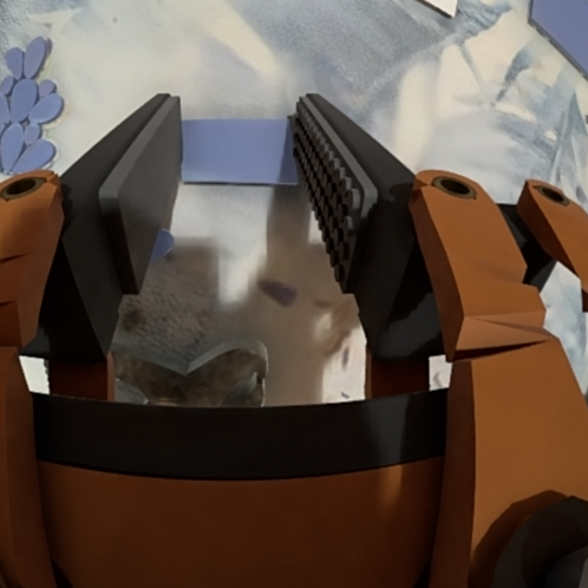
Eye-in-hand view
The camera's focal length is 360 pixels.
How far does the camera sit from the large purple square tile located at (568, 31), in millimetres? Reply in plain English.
Looks like 116 mm.
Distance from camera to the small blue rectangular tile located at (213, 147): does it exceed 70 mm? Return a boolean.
true
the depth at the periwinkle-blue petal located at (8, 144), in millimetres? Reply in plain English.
The periwinkle-blue petal located at (8, 144) sits about 92 mm away.
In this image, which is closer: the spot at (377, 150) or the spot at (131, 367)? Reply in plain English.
The spot at (377, 150) is closer to the camera.
